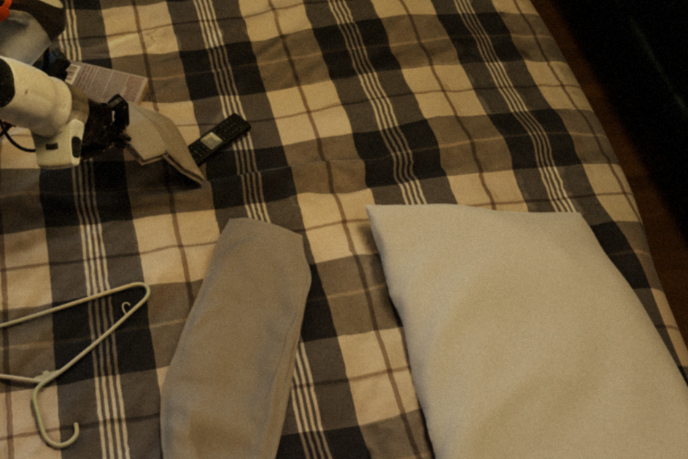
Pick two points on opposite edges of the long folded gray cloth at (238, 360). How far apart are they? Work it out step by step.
Real span ≈ 19.6 cm
Edges: (176, 348), (293, 371)
Span in the image = √((293 − 176)² + (371 − 348)²) = 119 px
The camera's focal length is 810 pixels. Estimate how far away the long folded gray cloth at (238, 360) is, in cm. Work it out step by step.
Distance from the camera = focal length × real span / span in the image = 810 × 19.6 / 119 = 133.4 cm
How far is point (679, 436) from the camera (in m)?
1.26
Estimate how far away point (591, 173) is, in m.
1.68
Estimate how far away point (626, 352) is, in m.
1.34
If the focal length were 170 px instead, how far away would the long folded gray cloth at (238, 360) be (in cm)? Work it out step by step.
Distance from the camera = focal length × real span / span in the image = 170 × 19.6 / 119 = 28.0 cm
